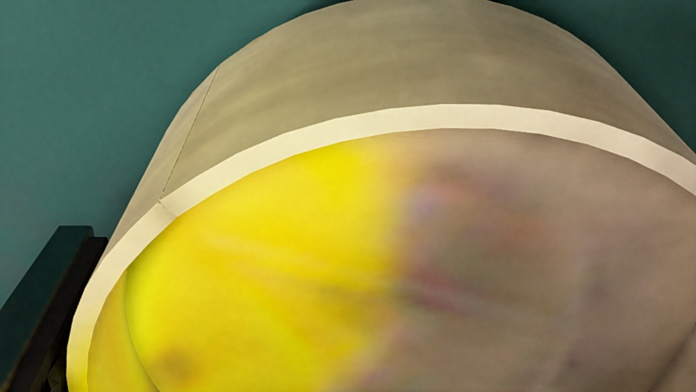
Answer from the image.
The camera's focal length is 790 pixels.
> How far does the camera sit from point (x=88, y=76), in cm?
Depth: 11.3 cm.
> Okay, point (x=665, y=129) versus point (x=71, y=86): which one's closer to the camera?
Point (x=665, y=129).
> Do you think point (x=78, y=0) or point (x=540, y=65) is closer to the camera?
Closer: point (x=540, y=65)
> Point (x=540, y=65) and point (x=71, y=86): distance, in cm?
7.2 cm or so.
> Guess how far point (x=236, y=378) is from the lens. Answer in cm.
The camera is 9.5 cm from point (x=236, y=378).
> Estimate the distance from the camera to point (x=195, y=368). Answer in cm.
Point (x=195, y=368) sits about 9.4 cm away.
> what is distance between point (x=236, y=378) and point (x=195, y=368)
Answer in cm.
That's roughly 0.5 cm.
